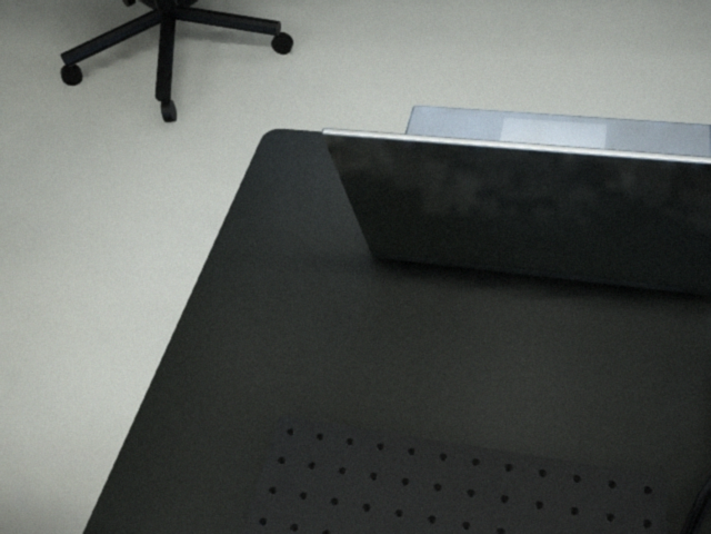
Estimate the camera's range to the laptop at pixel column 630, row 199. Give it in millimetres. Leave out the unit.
567
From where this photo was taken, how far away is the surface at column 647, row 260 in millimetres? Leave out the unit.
653
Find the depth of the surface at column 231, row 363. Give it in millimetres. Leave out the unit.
715
